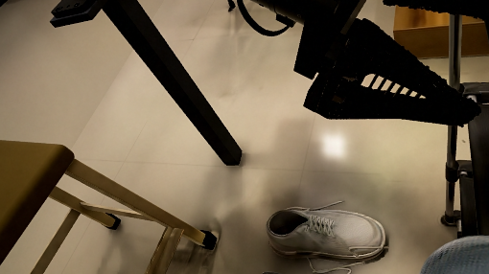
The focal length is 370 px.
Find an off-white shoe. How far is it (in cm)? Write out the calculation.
Location: (286, 226)
Endpoints: (271, 247), (381, 224)
Size in pixels = √((381 − 271)² + (247 − 224)²) = 112 px
Actual size ≈ 23.5 cm
Depth = focal length × actual size ÷ size in pixels = 370 × 23.5 ÷ 112 = 77.6 cm
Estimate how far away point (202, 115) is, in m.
0.836
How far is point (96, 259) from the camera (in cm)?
94.5
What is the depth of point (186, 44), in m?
1.485
